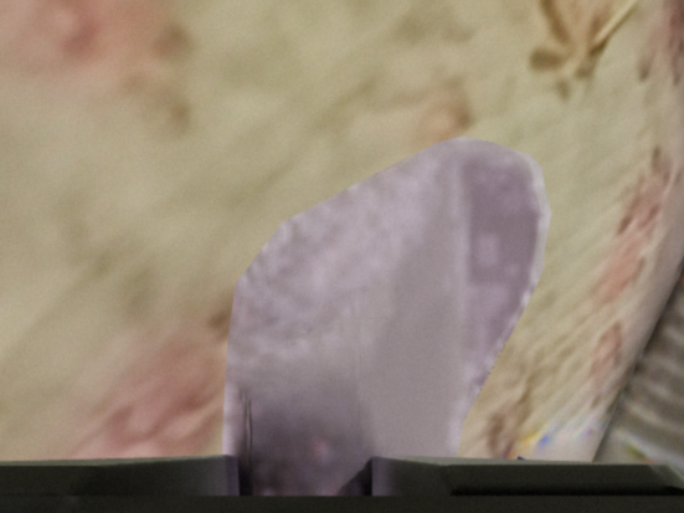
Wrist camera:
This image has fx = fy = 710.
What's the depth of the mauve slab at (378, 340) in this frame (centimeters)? 10.7 cm, roughly.
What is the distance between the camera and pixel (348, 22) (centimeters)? 26.5 cm or so.
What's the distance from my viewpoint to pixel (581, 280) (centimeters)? Pixel (581, 280) sits about 48.3 cm away.
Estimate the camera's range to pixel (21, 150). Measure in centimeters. It's 20.2 cm away.
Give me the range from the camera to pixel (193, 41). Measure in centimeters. I'd estimate 22.8 cm.
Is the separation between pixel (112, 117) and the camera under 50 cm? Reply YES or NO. YES
